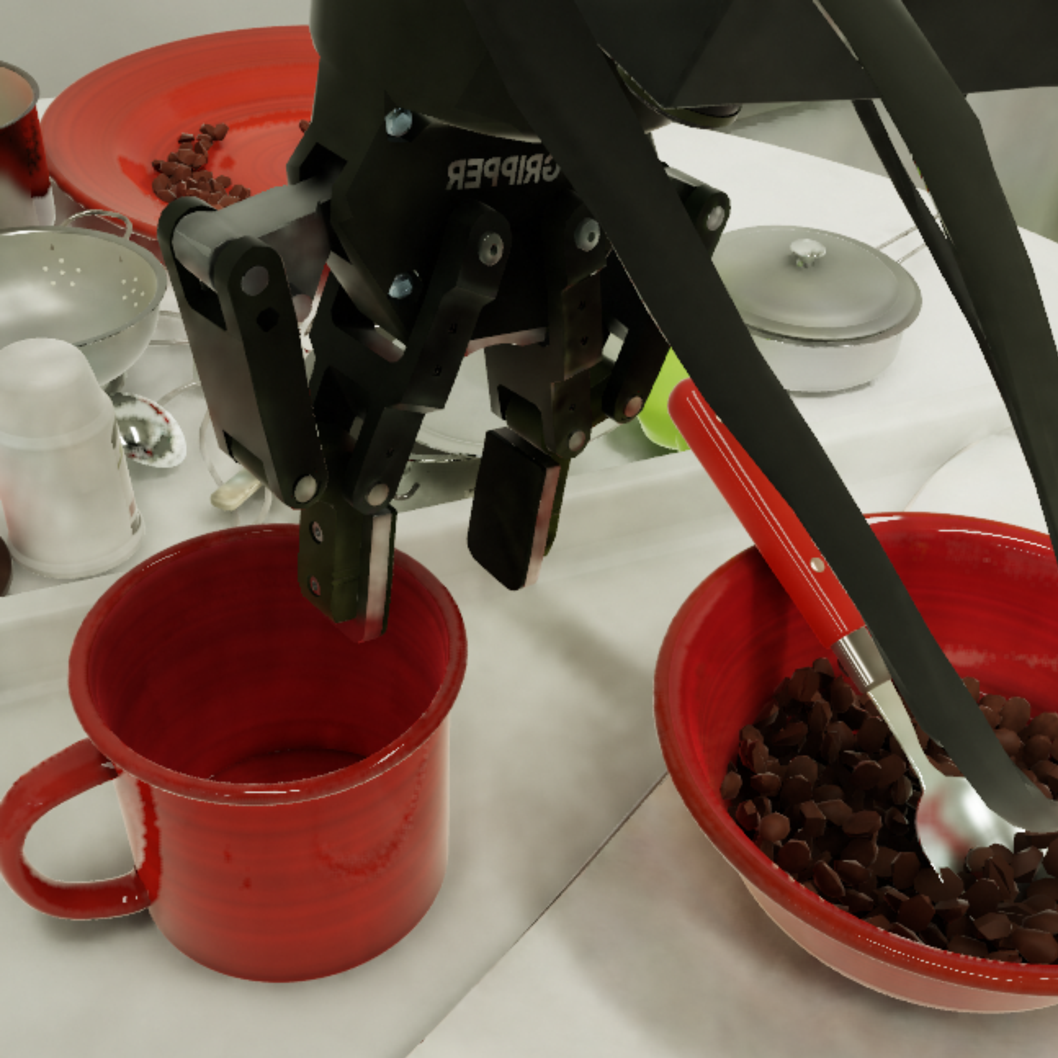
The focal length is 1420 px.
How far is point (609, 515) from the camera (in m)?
0.479
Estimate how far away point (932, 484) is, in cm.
51.0
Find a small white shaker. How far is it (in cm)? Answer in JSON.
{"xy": [69, 501], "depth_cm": 44.7}
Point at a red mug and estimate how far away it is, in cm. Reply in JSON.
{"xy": [304, 792], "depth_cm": 29.9}
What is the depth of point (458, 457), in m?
0.468
